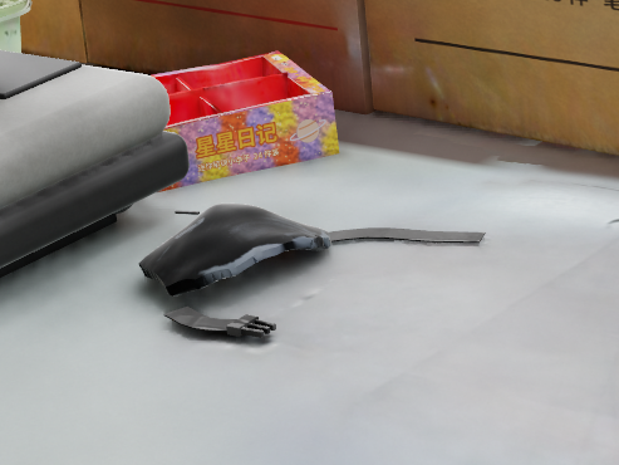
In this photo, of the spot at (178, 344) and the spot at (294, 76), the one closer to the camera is the spot at (178, 344).
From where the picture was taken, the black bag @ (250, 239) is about 326 cm away.
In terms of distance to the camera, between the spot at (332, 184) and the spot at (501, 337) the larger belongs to the spot at (332, 184).
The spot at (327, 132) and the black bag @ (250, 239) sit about 48 cm from each other.
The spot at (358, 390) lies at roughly 296 cm from the camera.
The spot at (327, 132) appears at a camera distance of 371 cm.
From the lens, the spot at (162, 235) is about 349 cm away.
